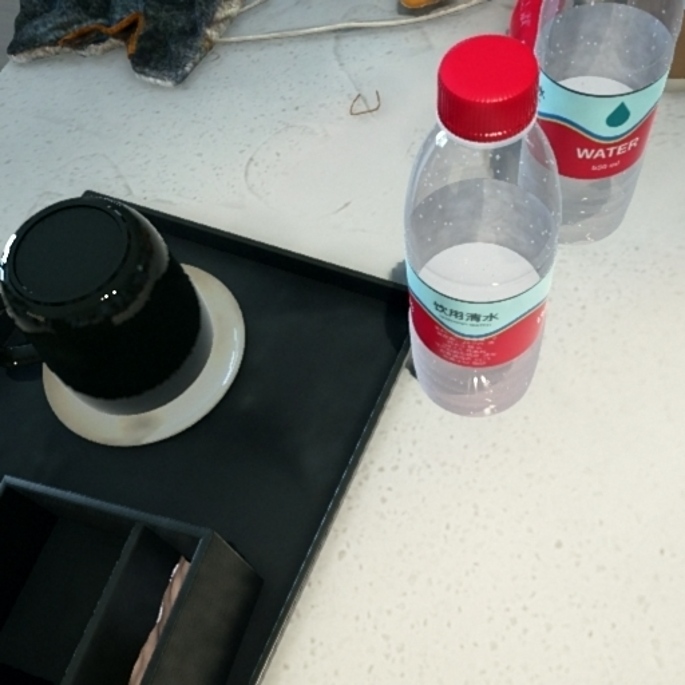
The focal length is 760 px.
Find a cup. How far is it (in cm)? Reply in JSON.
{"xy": [72, 301], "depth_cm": 33.3}
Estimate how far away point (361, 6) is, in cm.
56.4
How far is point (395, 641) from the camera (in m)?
0.348
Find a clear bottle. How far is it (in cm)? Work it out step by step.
Location: (494, 272)
Edges: (405, 259), (555, 263)
Size in the image = sqrt((555 - 405)^2 + (263 - 259)^2) = 150 px
True size ≈ 5.8 cm
Depth = focal length * true size / size in the image = 760 * 5.8 / 150 = 29.4 cm
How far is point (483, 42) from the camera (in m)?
0.238
